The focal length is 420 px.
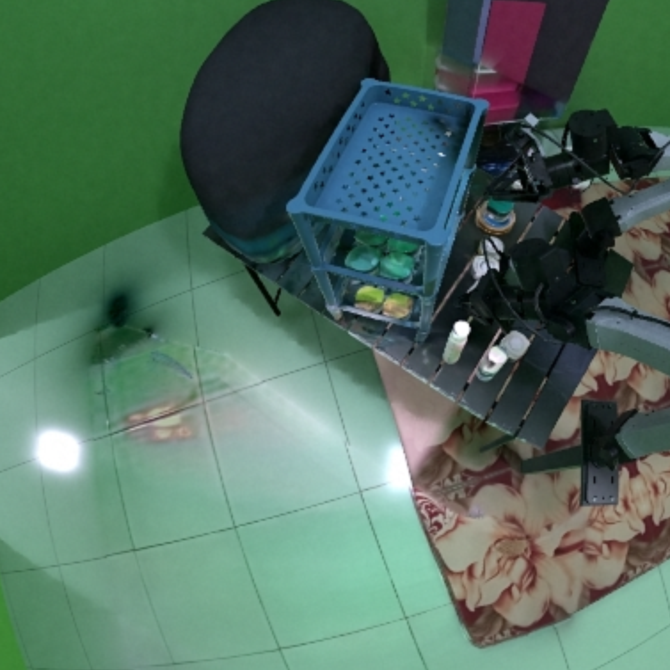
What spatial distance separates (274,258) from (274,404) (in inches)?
24.30

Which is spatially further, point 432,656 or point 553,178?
point 432,656

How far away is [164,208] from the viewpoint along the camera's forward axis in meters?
1.644

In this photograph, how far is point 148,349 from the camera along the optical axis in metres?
1.480

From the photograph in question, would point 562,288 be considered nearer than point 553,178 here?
Yes

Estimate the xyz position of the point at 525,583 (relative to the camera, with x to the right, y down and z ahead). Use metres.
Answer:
(0.543, 0.747, 1.000)

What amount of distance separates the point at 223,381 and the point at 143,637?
0.980 metres

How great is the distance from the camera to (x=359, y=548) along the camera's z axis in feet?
3.738

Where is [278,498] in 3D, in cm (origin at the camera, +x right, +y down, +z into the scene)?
(-19.0, 49.9, 122.8)

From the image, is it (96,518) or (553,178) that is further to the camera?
(96,518)

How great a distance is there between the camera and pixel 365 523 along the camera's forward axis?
3.819ft

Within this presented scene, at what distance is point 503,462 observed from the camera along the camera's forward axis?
1144 millimetres

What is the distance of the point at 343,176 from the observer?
0.559m

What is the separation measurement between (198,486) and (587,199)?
1.822 m

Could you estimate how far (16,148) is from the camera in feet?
3.584

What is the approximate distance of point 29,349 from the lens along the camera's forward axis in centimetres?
159.2

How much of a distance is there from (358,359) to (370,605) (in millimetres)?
775
